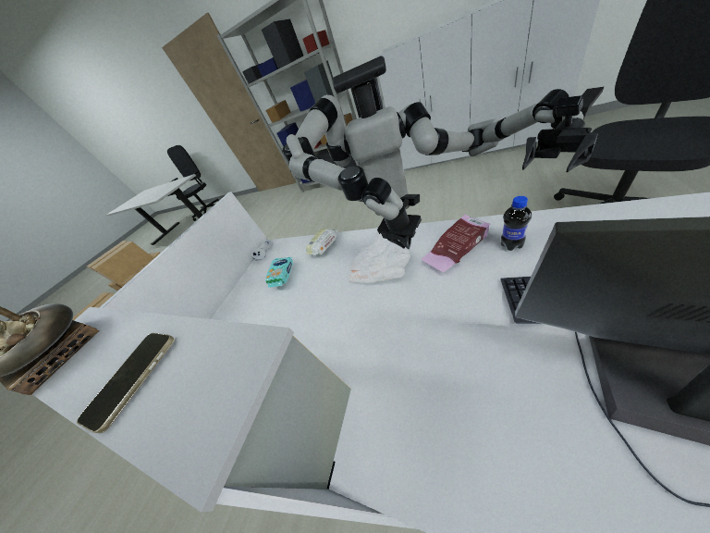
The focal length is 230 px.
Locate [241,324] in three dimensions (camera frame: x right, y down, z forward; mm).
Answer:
(-188, 96, 373)

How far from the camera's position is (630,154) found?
111.4 cm

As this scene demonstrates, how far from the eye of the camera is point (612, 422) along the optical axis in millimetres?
360

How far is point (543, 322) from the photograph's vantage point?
39.3 cm

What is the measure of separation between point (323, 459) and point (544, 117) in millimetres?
1008

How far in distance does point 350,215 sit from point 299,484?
2381 millimetres

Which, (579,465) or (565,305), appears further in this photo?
(579,465)

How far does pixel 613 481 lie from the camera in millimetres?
329

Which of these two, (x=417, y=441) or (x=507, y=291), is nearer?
(x=417, y=441)

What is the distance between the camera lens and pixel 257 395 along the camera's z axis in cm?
27.9

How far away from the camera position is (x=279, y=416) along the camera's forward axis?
32.3 cm

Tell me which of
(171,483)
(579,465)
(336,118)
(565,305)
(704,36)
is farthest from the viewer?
(704,36)

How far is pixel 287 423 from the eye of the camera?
1.111 feet

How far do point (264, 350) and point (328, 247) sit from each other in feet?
2.210

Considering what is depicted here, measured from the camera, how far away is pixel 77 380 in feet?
1.363

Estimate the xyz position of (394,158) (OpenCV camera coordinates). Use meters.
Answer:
(0.157, -0.429, 0.898)

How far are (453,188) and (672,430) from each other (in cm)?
223.2
